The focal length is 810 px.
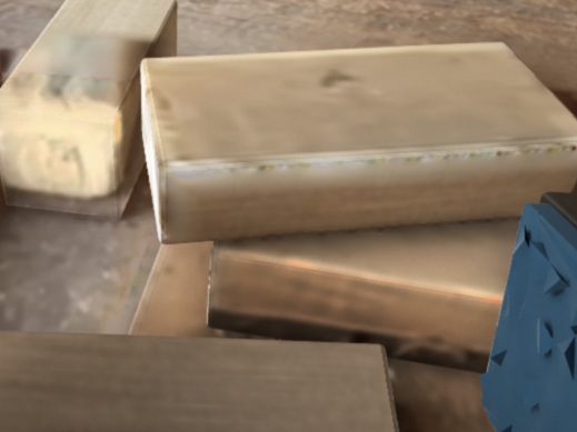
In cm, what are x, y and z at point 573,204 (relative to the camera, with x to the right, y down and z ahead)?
(2.5, -0.1, 7.3)

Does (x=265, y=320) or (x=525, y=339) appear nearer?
(x=525, y=339)

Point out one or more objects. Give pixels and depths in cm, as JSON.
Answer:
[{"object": "straight block", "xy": [338, 173], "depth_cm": 9.5}, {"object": "small block", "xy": [43, 113], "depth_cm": 13.0}]

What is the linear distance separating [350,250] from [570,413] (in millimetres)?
41

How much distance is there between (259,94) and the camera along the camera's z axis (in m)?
0.100

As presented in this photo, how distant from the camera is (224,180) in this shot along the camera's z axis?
0.300 ft

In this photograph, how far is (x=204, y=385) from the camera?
0.088m

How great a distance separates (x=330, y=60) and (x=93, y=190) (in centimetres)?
5.4

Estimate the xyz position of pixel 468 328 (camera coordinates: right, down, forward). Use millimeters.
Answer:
(22, 14, 101)

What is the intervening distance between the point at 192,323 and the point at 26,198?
0.052m

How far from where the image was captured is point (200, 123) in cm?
9.4

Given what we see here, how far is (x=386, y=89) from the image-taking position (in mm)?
104

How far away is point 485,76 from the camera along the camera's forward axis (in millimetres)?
109

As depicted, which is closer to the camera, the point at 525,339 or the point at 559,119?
the point at 525,339

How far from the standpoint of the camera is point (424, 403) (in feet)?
0.336

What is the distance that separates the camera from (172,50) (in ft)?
0.537

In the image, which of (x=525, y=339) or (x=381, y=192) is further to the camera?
(x=381, y=192)
